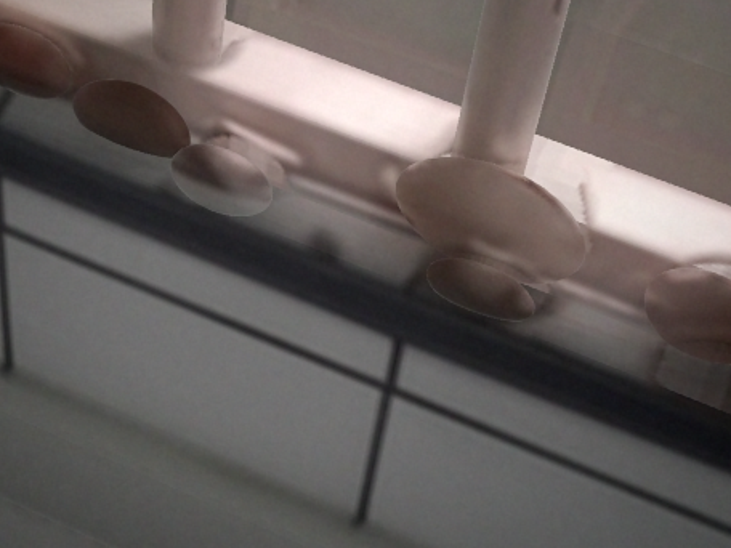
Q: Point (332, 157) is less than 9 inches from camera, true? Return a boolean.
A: false
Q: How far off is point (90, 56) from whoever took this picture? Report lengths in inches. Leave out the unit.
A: 19.4
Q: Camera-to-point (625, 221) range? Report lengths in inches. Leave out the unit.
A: 18.0
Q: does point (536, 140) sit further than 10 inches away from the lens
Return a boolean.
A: true
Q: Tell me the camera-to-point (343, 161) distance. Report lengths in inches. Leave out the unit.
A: 18.8
